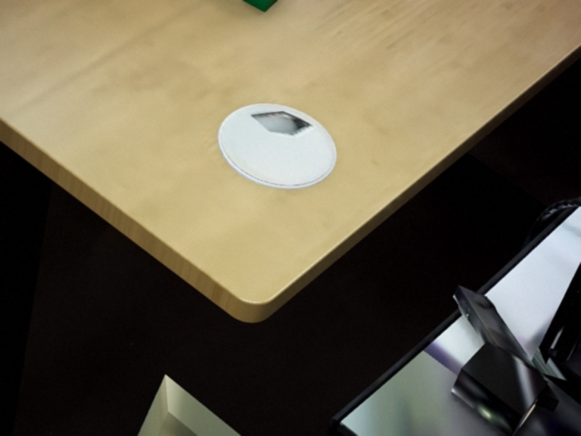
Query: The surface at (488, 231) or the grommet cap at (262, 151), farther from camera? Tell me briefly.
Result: Looks like the surface at (488, 231).
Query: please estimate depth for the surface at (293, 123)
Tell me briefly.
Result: Depth: 4.4 ft.
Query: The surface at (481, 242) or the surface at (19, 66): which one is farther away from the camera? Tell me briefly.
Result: I'd go with the surface at (481, 242).
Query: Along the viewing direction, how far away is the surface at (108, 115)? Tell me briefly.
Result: The surface at (108, 115) sits about 4.3 ft away.
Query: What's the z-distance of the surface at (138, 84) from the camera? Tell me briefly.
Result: 4.4 ft.
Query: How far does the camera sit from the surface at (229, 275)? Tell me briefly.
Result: I'd estimate 4.0 ft.
